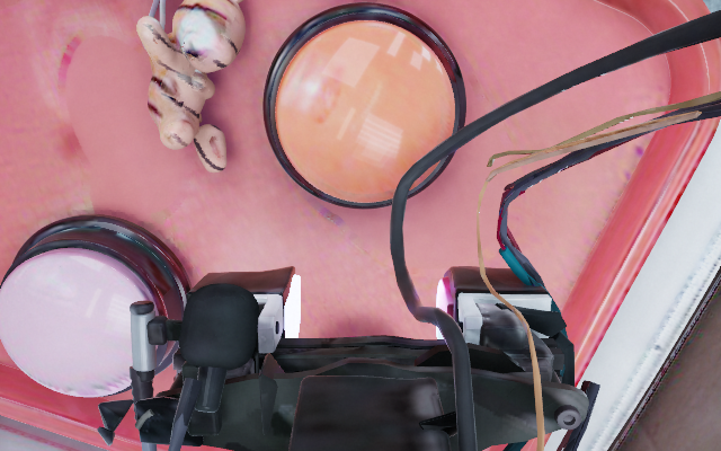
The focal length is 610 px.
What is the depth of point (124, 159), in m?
0.28
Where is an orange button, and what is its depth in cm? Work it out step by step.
Pixel: (367, 91)
Opposite edges: (288, 175), (428, 24)
Size in pixels = sqrt((428 - 288)^2 + (175 - 24)^2) = 206 px
Real size: about 8.5 cm
Distance = focal length * real size / size in pixels = 610 * 8.5 / 206 = 25.2 cm
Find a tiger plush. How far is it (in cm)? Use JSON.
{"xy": [185, 55], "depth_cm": 23.9}
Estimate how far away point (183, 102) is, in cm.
24.6
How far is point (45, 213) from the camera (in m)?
0.29
